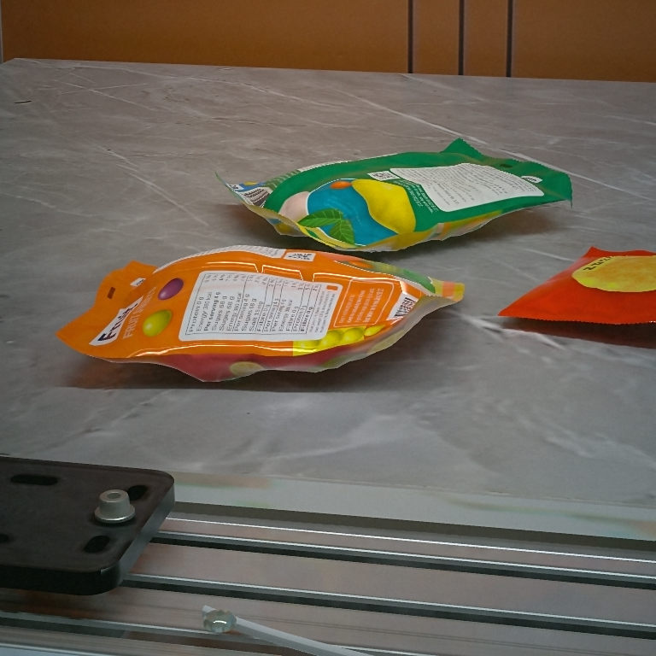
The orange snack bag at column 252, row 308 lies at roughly 679 mm from the camera.
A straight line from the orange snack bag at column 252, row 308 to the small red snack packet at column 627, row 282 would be 164 mm long.
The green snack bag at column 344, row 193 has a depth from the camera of 837 mm.
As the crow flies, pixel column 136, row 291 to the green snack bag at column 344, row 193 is 156 mm.
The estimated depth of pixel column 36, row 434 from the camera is 638 mm.
